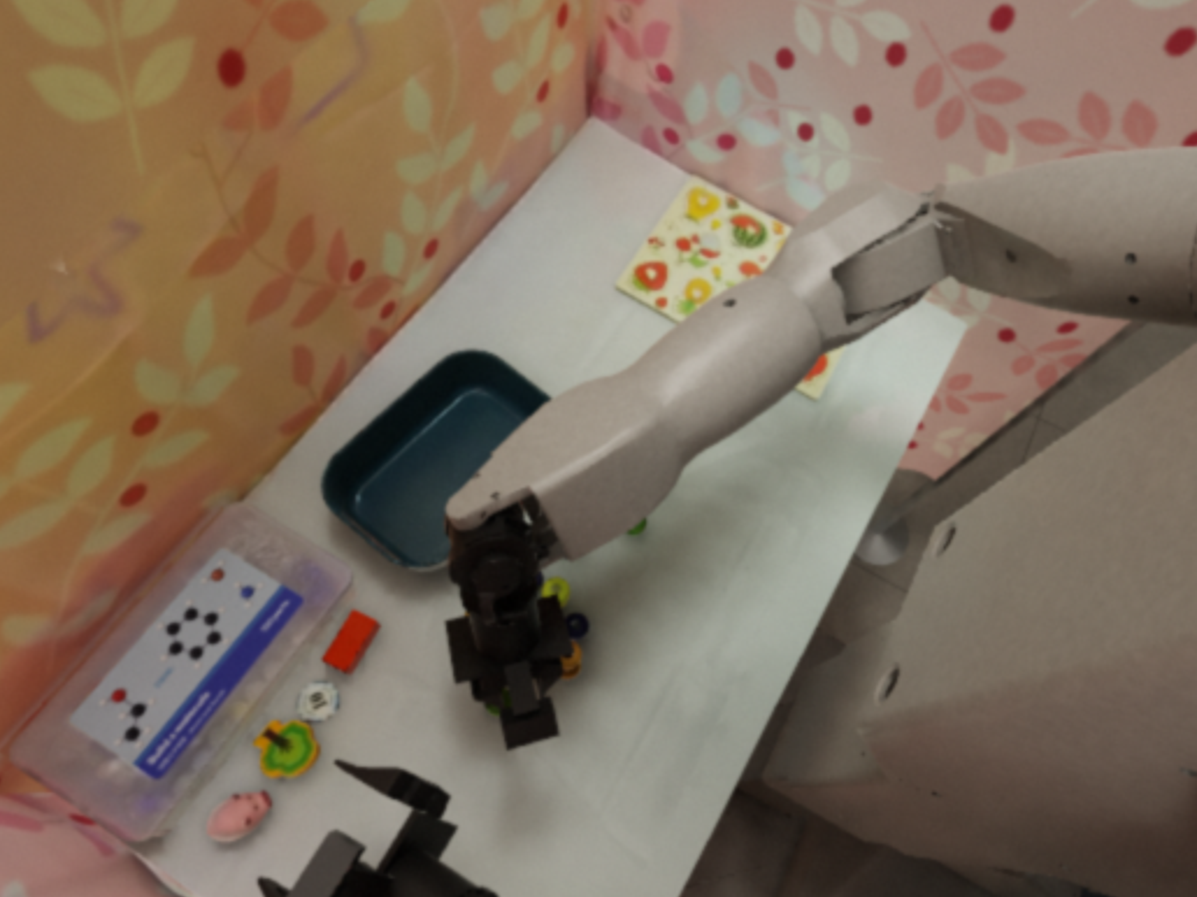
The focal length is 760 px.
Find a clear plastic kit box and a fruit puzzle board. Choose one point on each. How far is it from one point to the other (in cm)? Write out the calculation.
Clear plastic kit box: at (177, 700), depth ~ 68.9 cm
Fruit puzzle board: at (658, 245), depth ~ 100.9 cm
Difference across the image ~ 67.5 cm
Depth difference = 100.9 - 68.9 = 32.0 cm
Distance = sqrt(difference across the image**2 + depth difference**2) = sqrt(67.5**2 + 32.0**2) = 74.7 cm
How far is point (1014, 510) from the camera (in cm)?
46.8
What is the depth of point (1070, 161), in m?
0.550
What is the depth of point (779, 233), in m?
1.045
